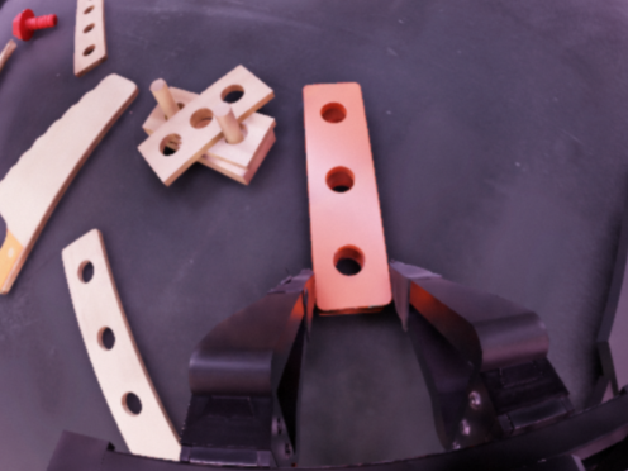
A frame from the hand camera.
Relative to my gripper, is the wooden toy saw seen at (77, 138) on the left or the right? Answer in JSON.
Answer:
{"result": "left"}
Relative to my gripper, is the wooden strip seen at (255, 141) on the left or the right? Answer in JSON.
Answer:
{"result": "left"}
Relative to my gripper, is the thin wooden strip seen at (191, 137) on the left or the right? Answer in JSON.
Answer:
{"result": "left"}
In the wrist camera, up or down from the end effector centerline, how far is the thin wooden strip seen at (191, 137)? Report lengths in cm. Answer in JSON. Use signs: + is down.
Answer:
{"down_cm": -5.1}
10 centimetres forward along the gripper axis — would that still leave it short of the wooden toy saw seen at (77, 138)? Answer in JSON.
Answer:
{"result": false}
